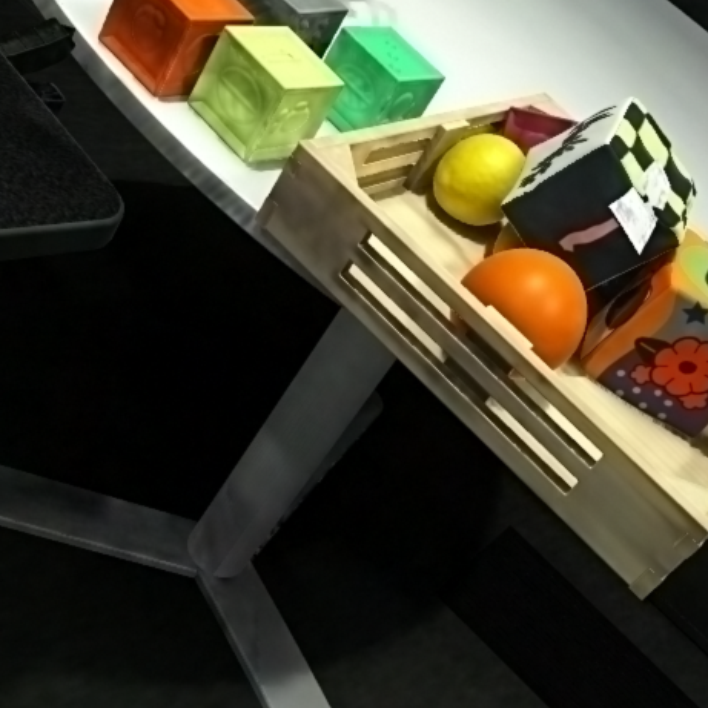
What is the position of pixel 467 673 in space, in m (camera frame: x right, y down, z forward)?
(0.149, 0.420, 1.530)

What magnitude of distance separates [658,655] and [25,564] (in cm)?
95.8

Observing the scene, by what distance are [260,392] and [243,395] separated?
0.033m

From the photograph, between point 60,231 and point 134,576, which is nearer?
point 60,231

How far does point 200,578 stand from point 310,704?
0.201 metres

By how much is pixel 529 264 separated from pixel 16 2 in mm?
1836

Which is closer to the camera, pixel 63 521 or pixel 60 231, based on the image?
pixel 60 231

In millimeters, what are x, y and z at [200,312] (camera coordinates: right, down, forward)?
(-233, -62, 1802)

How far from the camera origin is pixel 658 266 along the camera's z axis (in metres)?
0.674

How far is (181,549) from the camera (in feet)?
4.676

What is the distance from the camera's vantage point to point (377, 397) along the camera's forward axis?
72.96 inches

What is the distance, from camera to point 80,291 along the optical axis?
5.580 ft

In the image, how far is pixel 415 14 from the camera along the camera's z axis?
986 mm

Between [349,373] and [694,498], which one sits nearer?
[694,498]

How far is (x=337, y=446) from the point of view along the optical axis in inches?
67.53

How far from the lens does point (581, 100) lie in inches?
41.09

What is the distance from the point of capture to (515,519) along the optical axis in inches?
71.56
